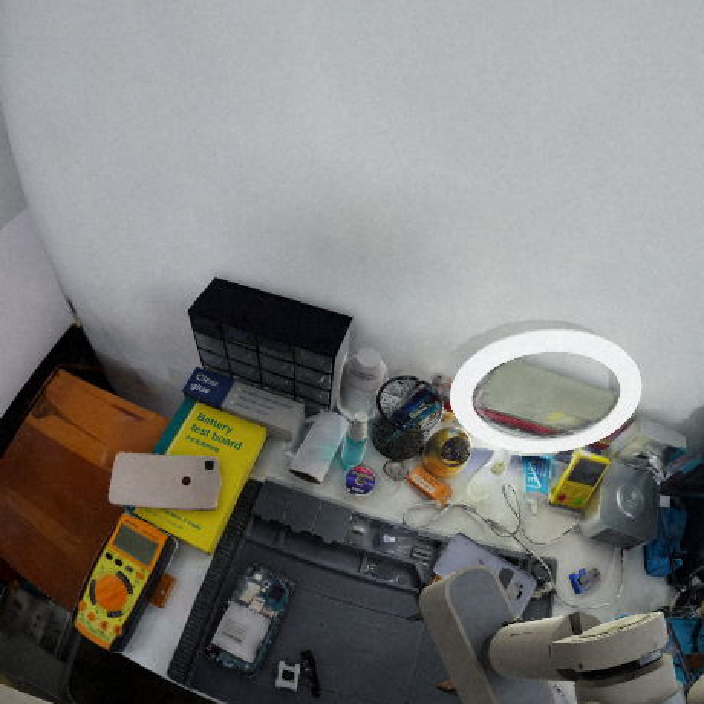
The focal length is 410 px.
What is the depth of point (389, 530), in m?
0.518
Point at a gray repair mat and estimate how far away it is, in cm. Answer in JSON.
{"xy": [354, 642], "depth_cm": 41.1}
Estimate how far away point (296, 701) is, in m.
0.345
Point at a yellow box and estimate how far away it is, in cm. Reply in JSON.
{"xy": [233, 441], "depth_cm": 53.3}
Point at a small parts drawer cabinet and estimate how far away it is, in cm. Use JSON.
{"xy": [257, 326], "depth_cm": 51.3}
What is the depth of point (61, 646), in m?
0.637
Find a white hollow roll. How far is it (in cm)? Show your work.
Pixel: (326, 432)
Edges: (296, 475), (328, 411)
Size in the image = sqrt((328 - 296)^2 + (475 - 411)^2) = 72 px
True size: about 10.6 cm
Depth = focal length * true size / size in the image = 410 * 10.6 / 72 = 60.4 cm
